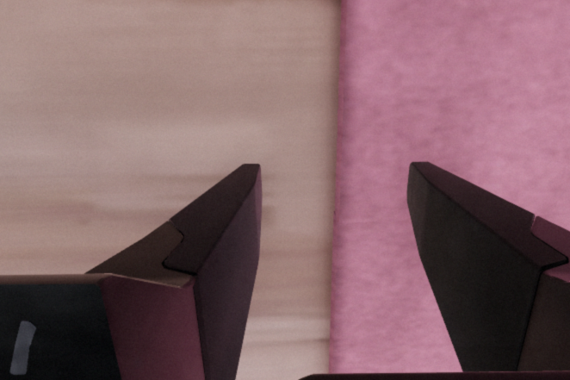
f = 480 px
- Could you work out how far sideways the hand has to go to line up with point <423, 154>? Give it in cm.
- right by 3.1 centimeters
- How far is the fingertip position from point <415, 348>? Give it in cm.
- ~10.1 centimeters
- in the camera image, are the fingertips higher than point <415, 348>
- yes
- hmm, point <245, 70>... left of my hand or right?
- left
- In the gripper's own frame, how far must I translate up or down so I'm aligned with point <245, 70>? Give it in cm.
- up by 1.8 centimeters
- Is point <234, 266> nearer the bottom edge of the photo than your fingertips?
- yes
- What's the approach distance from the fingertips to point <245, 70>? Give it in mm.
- ~34 millimeters
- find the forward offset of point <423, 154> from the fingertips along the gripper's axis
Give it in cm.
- ~3.2 centimeters
